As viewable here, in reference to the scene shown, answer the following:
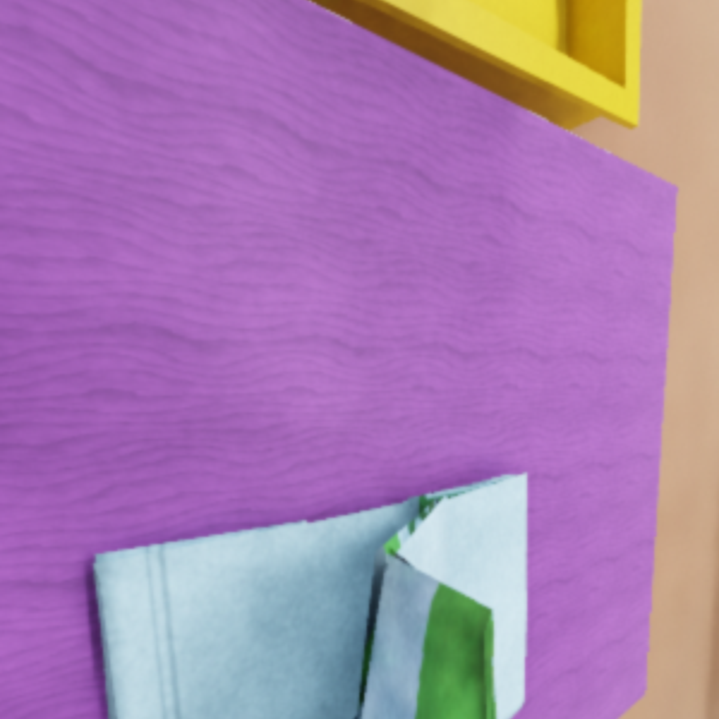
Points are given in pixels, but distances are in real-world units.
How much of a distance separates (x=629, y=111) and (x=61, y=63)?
1.319ft

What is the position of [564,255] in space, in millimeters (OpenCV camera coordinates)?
(135, -62, 303)

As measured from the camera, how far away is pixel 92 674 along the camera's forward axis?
176mm

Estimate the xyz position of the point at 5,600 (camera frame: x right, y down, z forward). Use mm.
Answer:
(-105, 79, 169)

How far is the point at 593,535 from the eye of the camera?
317 mm

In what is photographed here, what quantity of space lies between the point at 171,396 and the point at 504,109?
224 mm

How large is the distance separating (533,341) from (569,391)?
0.163 feet

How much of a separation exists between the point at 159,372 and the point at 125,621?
0.285 feet

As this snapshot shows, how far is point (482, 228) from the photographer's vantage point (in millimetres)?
270

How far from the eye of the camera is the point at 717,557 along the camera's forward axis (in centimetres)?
65.5

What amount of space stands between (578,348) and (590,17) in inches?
12.08

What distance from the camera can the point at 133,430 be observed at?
0.620 feet

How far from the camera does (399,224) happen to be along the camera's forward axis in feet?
0.804

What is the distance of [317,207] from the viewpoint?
0.743ft

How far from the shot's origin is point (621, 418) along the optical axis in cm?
33.6

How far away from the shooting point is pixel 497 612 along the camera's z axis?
243 millimetres

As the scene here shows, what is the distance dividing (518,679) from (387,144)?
0.304 m

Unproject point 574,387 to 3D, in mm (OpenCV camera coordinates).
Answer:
(150, 21, 307)
